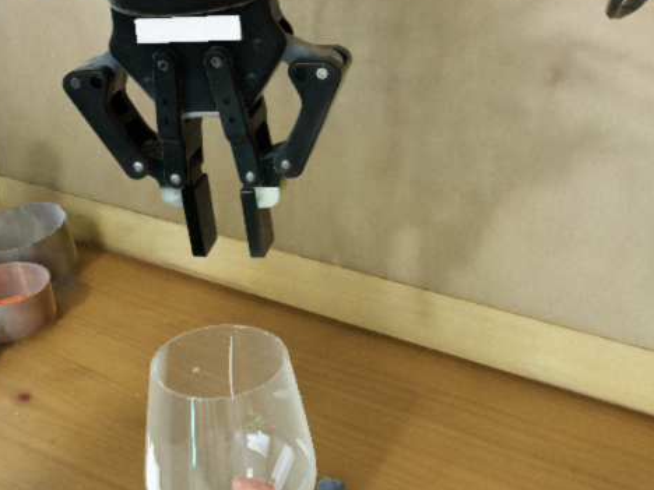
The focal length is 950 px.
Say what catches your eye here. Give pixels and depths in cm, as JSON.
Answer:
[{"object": "metal measuring cups", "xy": [23, 267], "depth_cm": 75.1}, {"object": "clear stemless glass", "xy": [256, 454], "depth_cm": 45.2}]

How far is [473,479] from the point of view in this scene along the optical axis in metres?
0.55

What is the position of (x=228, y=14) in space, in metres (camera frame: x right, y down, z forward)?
(-0.043, -0.100, 0.407)

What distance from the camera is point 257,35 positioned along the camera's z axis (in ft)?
1.34

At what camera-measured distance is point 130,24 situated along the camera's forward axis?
1.372ft

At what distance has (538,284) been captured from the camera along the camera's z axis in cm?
61.3

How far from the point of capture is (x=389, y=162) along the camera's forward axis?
648mm

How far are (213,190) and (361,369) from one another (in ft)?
0.64

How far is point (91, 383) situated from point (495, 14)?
0.36 meters

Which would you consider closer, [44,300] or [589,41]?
[589,41]

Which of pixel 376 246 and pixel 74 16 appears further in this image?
pixel 74 16

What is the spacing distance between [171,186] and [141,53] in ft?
0.21

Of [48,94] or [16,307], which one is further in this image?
[48,94]

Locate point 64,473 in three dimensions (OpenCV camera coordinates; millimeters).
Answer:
(-158, 138, 565)

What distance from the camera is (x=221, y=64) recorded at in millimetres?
411

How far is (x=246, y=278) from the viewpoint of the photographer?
752mm

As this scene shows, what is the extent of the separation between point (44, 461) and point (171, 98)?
27.2 cm

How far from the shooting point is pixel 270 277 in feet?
2.42
